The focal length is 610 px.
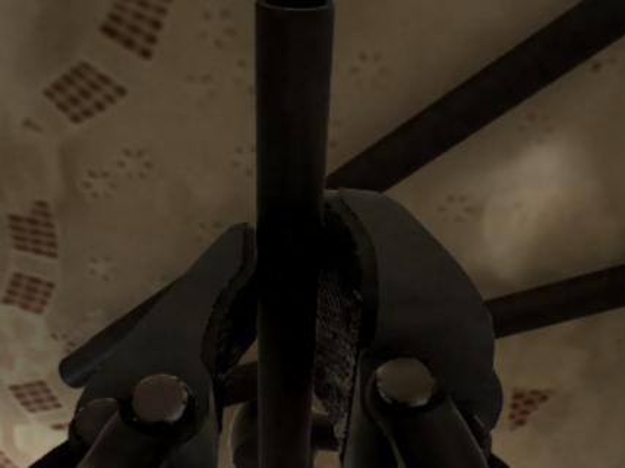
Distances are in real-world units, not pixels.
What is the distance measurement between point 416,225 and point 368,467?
0.04 m

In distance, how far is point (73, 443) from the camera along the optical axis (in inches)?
3.43

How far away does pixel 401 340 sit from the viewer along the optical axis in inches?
3.46

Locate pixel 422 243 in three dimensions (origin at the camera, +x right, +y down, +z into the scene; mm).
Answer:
(17, 1, 92)

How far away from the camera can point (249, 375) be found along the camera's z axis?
0.22 metres

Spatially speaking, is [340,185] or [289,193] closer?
[289,193]

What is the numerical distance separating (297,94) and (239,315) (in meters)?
0.04

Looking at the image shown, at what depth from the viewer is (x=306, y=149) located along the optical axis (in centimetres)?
11.1

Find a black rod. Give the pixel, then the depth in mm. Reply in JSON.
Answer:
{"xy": [423, 138], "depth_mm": 168}

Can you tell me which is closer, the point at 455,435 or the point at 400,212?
the point at 455,435

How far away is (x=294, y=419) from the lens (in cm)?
14.9

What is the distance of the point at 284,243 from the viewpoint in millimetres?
121

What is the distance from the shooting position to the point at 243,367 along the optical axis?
223 millimetres

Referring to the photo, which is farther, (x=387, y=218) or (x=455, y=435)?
(x=387, y=218)

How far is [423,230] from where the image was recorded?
0.09 meters

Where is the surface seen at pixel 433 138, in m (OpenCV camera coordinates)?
(0.033, -0.026, 0.167)

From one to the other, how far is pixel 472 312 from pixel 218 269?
0.05 m

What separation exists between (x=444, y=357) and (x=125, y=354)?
1.99 inches
